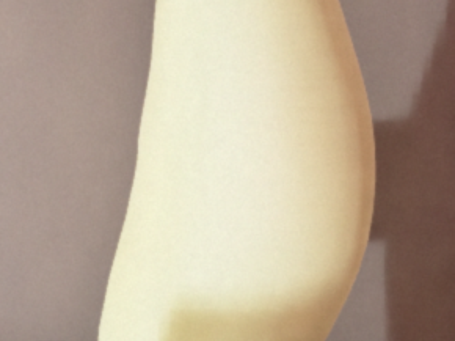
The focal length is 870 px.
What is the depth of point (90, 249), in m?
0.15
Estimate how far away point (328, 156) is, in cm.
8.6
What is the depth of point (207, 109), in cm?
8.6
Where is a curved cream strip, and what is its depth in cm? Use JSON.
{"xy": [243, 65], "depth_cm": 8.5}
